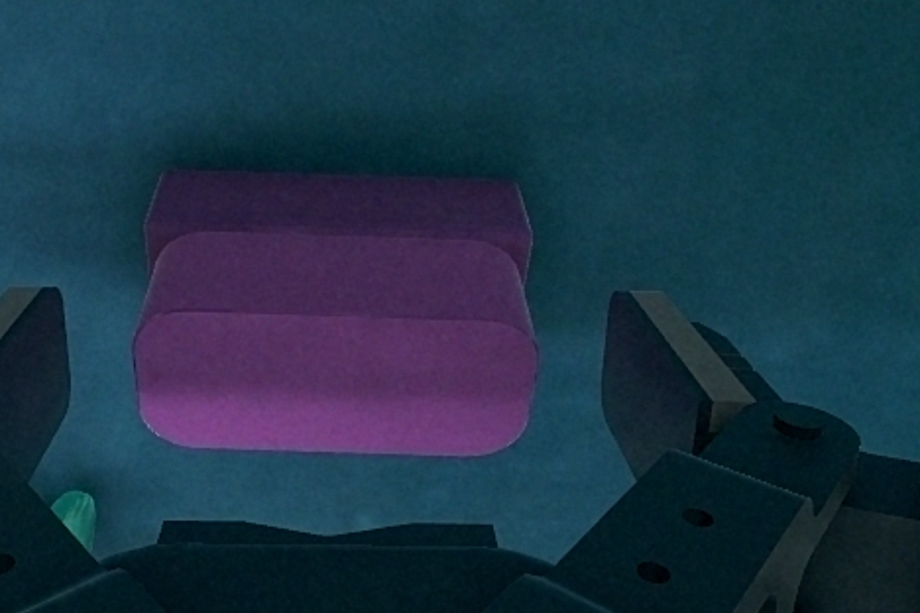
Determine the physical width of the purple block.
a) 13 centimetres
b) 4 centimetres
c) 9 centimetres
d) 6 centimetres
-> d
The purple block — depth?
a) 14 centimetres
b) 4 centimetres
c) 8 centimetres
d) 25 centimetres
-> a
